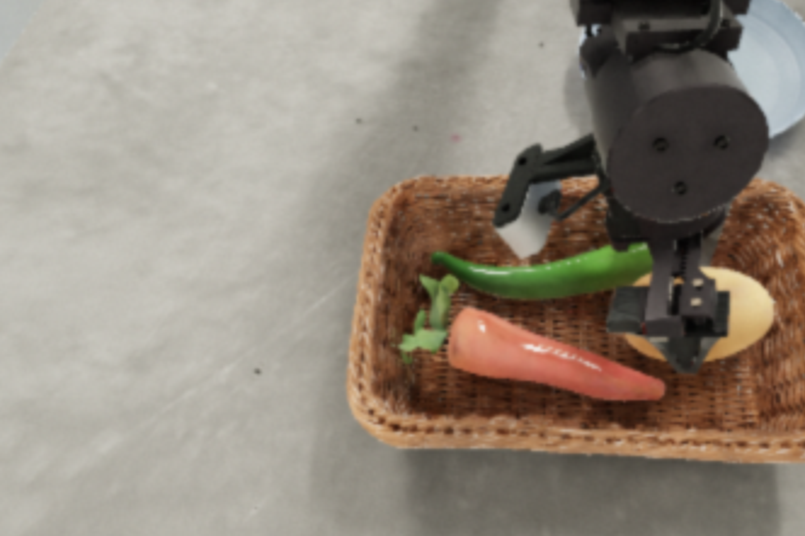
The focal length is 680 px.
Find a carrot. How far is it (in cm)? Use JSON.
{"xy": [532, 360], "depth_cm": 43.2}
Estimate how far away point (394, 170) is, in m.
0.570
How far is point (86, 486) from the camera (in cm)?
46.7
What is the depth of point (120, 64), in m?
0.651
